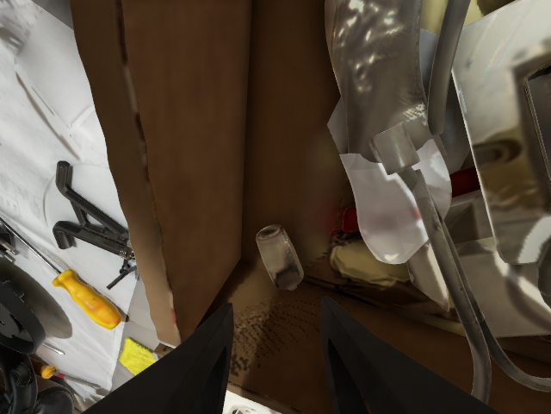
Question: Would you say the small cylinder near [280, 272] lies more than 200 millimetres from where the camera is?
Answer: No

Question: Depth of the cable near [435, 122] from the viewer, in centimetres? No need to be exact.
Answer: The depth is 7 centimetres.

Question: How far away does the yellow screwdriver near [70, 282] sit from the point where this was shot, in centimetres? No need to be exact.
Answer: I'd estimate 23 centimetres.

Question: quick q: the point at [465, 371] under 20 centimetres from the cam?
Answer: Yes

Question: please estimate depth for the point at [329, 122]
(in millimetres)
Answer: Around 101 millimetres.

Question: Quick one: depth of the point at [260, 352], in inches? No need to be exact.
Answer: Around 5 inches.

